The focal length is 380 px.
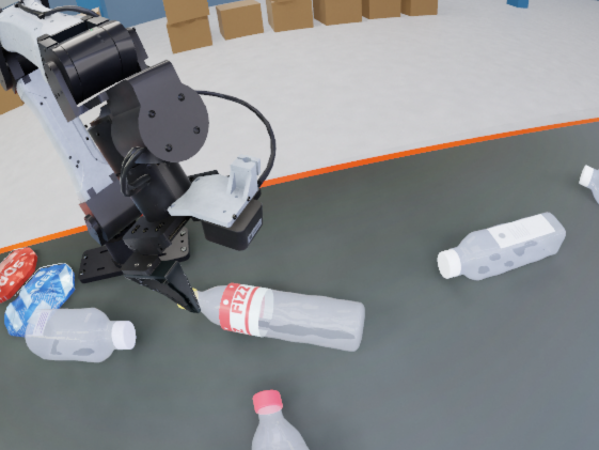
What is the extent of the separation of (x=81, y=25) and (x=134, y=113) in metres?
0.14

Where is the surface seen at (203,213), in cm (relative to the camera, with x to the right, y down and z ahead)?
(-7.7, -0.9, 30.0)

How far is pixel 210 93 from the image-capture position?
0.43 meters

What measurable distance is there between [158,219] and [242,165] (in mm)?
97

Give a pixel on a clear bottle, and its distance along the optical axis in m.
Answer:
(335, 331), 0.418 m

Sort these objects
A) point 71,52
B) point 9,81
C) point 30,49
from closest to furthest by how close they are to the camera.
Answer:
point 71,52
point 30,49
point 9,81

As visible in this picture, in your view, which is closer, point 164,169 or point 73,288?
point 164,169

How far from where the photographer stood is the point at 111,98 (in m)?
0.25

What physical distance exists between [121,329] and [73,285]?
0.19 metres

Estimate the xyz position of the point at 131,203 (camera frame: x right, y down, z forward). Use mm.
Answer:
(-233, -29, 495)

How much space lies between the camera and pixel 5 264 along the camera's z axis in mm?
583

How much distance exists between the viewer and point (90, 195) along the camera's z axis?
456 mm

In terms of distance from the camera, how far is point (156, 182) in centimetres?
31.5

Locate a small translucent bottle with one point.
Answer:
(84, 326)

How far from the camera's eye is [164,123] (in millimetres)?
241

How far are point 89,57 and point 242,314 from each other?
0.32m

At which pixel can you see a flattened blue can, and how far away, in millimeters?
[56,292], 534 millimeters

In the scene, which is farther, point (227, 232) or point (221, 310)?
point (221, 310)

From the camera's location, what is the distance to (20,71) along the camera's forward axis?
0.38 meters

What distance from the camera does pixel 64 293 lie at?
53.7 cm
